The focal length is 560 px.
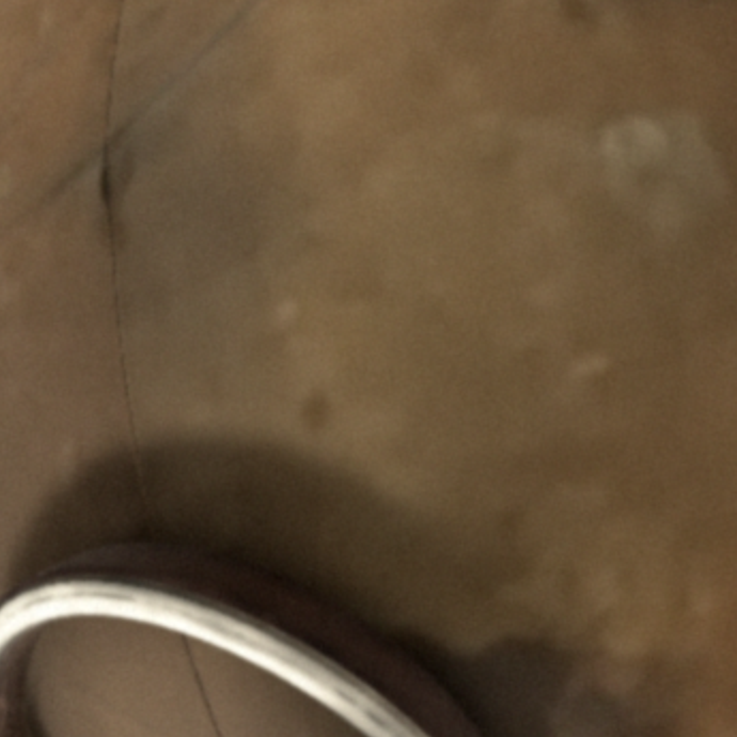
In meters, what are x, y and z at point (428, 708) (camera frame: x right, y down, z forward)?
(0.010, 0.065, 0.094)

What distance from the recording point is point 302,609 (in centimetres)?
10.2

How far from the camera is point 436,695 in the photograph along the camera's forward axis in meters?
0.101

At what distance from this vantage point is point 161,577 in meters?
0.100

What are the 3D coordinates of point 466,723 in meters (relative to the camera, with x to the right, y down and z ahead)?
(0.019, 0.075, 0.102)

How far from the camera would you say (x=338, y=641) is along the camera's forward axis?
0.317ft

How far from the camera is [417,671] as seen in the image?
4.08 inches

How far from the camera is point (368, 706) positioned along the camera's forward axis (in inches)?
3.49

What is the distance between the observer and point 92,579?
0.331ft

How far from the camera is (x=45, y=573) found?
0.106m

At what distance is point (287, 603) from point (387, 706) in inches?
1.09

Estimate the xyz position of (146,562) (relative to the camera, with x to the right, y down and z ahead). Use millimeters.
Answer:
(-47, 37, 105)

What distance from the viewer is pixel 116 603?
0.099 m
